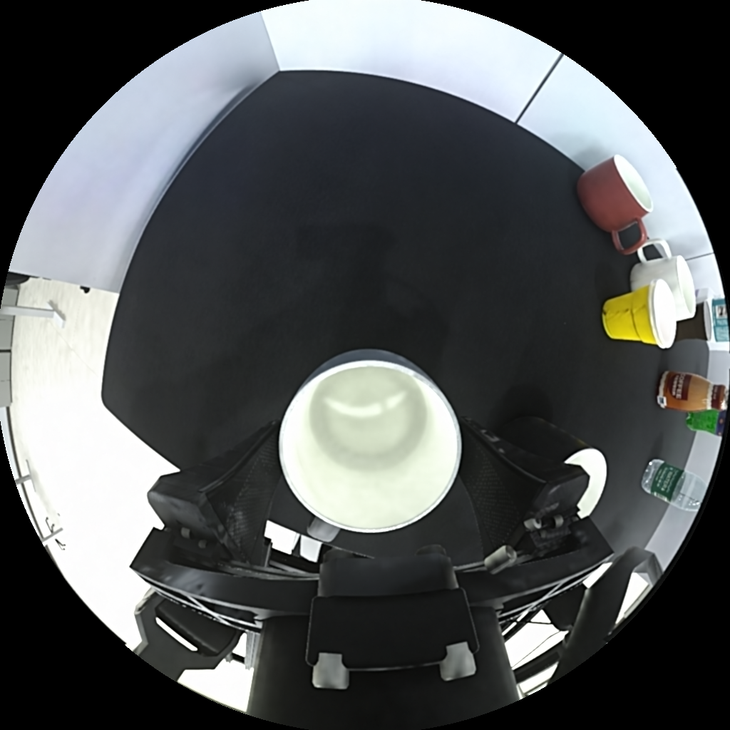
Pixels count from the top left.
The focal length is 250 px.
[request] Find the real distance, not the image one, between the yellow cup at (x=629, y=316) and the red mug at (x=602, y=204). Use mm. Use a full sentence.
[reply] The real-world distance between the yellow cup at (x=629, y=316) and the red mug at (x=602, y=204) is approximately 142 mm.
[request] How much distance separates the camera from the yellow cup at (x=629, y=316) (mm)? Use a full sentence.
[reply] The yellow cup at (x=629, y=316) is at a depth of 165 mm.
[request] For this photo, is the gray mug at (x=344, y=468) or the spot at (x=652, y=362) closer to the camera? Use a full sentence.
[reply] Looking at the gray mug at (x=344, y=468) and the spot at (x=652, y=362), the camera sits closer to the gray mug at (x=344, y=468).
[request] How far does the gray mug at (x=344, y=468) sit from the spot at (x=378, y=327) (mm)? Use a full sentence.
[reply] The distance from the spot at (x=378, y=327) to the gray mug at (x=344, y=468) is 117 mm.
